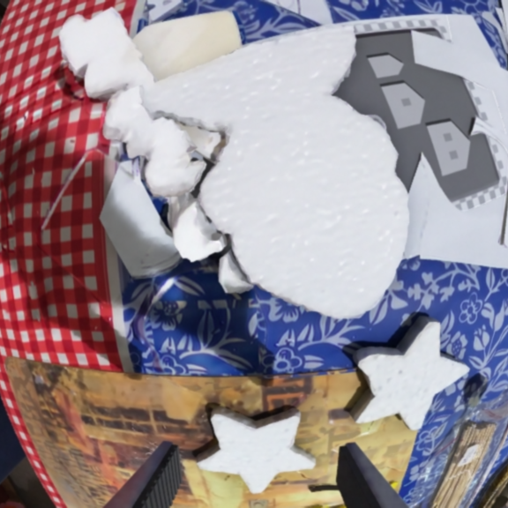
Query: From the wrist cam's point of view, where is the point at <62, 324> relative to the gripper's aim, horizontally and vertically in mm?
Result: left 130 millimetres; up 51 millimetres
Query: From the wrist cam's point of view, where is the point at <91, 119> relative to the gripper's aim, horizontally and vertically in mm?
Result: left 105 millimetres; up 178 millimetres
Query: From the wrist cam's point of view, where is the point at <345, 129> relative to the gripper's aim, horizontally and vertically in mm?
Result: right 44 millimetres; up 157 millimetres
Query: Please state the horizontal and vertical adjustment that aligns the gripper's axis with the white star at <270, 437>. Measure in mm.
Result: right 6 millimetres; down 15 millimetres
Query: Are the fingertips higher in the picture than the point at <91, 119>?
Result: no
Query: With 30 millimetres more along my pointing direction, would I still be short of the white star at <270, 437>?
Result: yes
